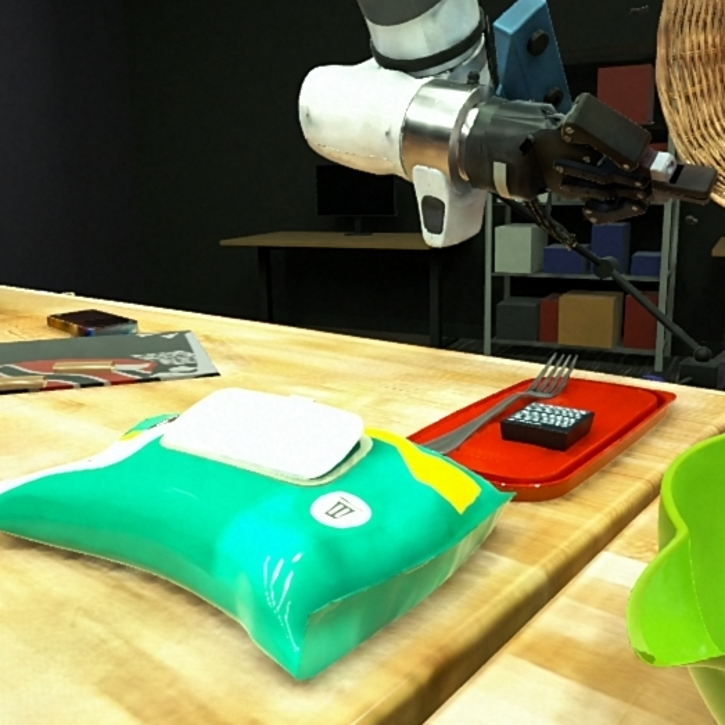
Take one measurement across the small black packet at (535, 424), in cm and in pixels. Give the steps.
Physical size ≈ 5.7 cm
Opposite edges: (503, 419), (589, 433)
Apparent size = √((589 − 503)² + (433 − 419)²) = 87 px
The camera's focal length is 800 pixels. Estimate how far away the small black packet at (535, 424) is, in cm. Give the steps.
Distance = focal length × physical size / apparent size = 800 × 5.7 / 87 = 52.4 cm
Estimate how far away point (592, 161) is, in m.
0.568
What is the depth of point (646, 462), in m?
0.503
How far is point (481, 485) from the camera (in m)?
0.402
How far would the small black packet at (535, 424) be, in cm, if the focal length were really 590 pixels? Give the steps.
Distance = focal length × physical size / apparent size = 590 × 5.7 / 87 = 38.7 cm
